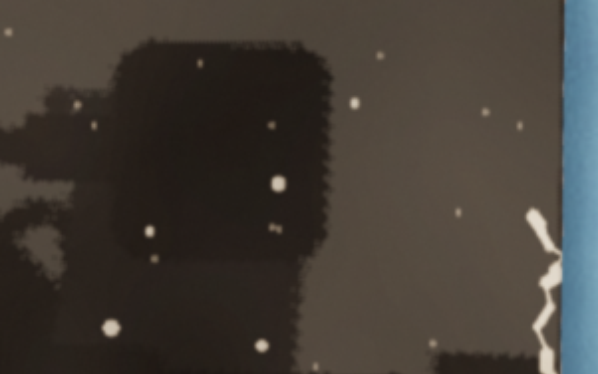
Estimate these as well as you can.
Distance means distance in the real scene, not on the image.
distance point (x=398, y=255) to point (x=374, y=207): 0.005 m
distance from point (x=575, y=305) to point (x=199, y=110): 0.046 m
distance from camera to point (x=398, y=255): 0.104 m
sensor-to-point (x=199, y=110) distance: 0.102 m
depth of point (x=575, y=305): 0.116 m
